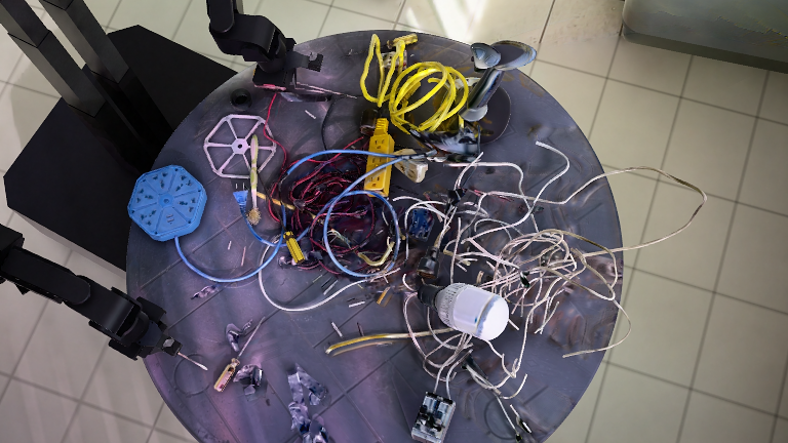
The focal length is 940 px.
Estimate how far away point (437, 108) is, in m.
1.896
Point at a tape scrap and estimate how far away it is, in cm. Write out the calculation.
Location: (316, 388)
Opposite edges: (297, 371), (325, 396)
Apparent size = sqrt((325 - 297)^2 + (396 - 371)^2) = 38 px
True size ≈ 6.8 cm
Depth = focal length * true size / apparent size = 940 * 6.8 / 38 = 168.2 cm
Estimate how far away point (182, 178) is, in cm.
185.2
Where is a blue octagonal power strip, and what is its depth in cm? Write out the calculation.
Location: (165, 193)
Opposite edges: (142, 229), (192, 176)
Apparent size = sqrt((192 - 142)^2 + (229 - 176)^2) = 73 px
True size ≈ 14.1 cm
Depth = focal length * true size / apparent size = 940 * 14.1 / 73 = 181.6 cm
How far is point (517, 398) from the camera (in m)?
1.684
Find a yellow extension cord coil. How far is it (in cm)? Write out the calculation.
Location: (450, 141)
Opposite edges: (404, 132), (441, 64)
Apparent size = sqrt((441 - 404)^2 + (132 - 64)^2) = 77 px
True size ≈ 14.8 cm
Depth = focal length * true size / apparent size = 940 * 14.8 / 77 = 180.7 cm
